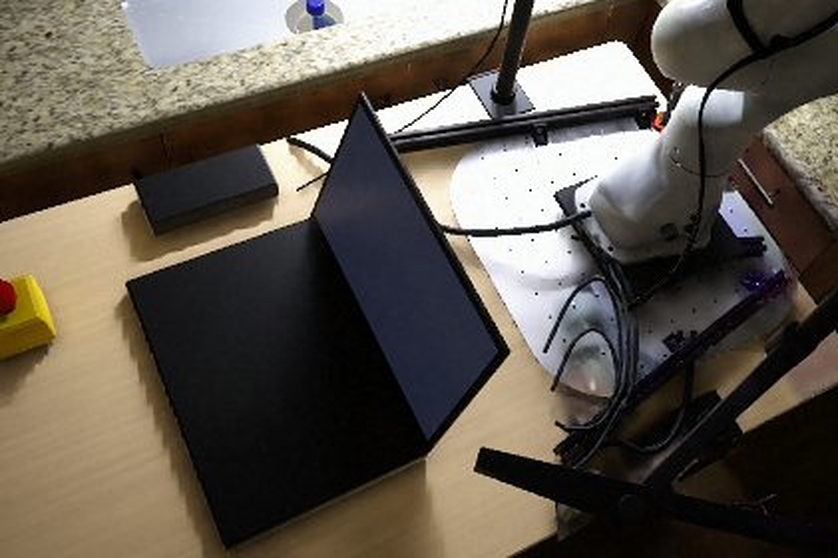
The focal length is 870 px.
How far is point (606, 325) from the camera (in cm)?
124.0
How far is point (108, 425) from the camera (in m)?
1.064
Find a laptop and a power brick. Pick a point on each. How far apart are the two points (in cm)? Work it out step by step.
Laptop: pixel (317, 379), depth ≈ 111.3 cm
Power brick: pixel (166, 198), depth ≈ 119.9 cm
Difference across the image ≈ 32.7 cm
Depth difference = 119.9 - 111.3 = 8.6 cm
Distance = sqrt(difference across the image^2 + depth difference^2) = sqrt(32.7^2 + 8.6^2) = 33.8 cm
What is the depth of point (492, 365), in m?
0.936
